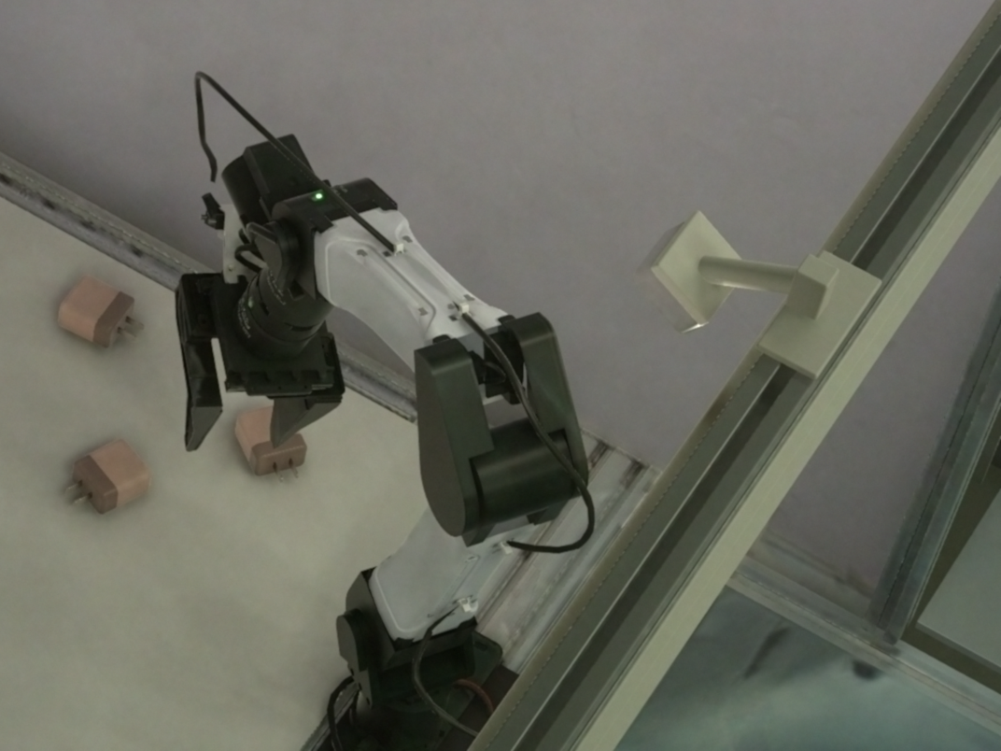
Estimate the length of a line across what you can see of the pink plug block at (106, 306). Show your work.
Actual span ≈ 4.5 cm
Endpoints: (90, 340), (116, 288)
Span in pixels = √((116 - 90)² + (340 - 288)²) = 58 px
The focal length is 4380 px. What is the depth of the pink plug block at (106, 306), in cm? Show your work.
Distance from the camera = focal length × actual span / span in pixels = 4380 × 4.5 / 58 = 339.8 cm
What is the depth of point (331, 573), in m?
3.227
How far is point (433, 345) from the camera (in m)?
2.795
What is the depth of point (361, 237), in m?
2.923
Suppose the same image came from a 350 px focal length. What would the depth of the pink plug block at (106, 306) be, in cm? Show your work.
Distance from the camera = focal length × actual span / span in pixels = 350 × 4.5 / 58 = 27.2 cm
